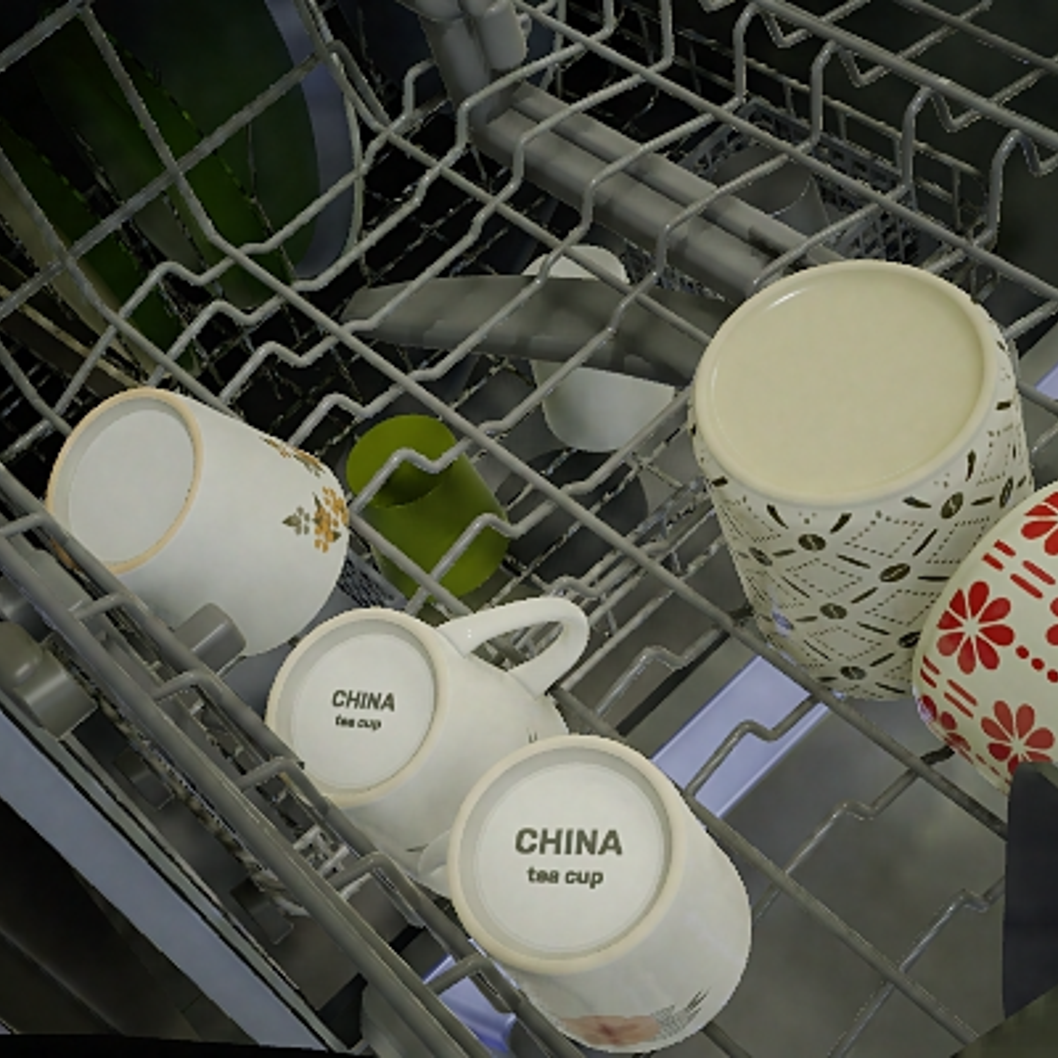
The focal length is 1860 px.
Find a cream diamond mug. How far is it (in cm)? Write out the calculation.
Location: (868, 461)
Opposite edges: (725, 531), (1023, 425)
Size in the image = √((1023 - 725)² + (531 - 425)²) = 316 px
Physical size ≈ 7.6 cm
Distance from the camera = focal length · physical size / size in the image = 1860 · 7.6 / 316 = 44.7 cm
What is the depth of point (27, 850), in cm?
101.9
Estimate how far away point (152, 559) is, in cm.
51.1
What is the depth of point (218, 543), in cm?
51.9
